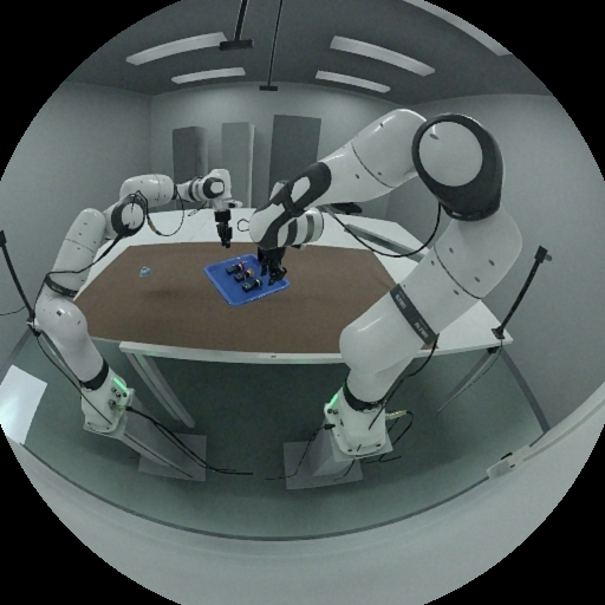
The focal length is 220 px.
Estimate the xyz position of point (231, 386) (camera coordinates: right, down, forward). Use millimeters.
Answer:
(-455, 538, 1312)

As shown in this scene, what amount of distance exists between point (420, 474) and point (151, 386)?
1.50 meters

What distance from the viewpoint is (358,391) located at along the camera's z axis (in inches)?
19.33

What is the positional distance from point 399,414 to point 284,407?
2.811ft

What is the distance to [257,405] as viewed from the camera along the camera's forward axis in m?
1.23

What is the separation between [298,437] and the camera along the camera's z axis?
1100mm

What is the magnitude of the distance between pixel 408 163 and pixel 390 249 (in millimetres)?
1225

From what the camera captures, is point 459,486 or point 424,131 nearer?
point 424,131

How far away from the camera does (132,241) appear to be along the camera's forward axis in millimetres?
1202

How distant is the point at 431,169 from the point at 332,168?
0.582ft

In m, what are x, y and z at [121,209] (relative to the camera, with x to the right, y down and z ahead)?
(-0.454, -0.232, 0.398)

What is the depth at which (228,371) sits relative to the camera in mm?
1401

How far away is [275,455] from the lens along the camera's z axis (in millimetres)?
1002

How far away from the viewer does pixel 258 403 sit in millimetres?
1247

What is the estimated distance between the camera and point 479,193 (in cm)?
15.1

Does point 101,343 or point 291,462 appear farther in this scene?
point 101,343

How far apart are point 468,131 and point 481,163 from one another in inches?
1.30

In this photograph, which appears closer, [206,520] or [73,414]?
[206,520]

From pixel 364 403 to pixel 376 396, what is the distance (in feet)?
0.12

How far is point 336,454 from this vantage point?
1.668 ft

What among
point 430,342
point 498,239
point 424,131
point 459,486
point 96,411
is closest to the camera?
point 424,131

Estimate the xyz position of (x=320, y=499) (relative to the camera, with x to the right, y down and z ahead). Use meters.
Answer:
(0.092, 0.988, 0.820)

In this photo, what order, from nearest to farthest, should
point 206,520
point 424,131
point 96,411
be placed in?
point 424,131, point 96,411, point 206,520
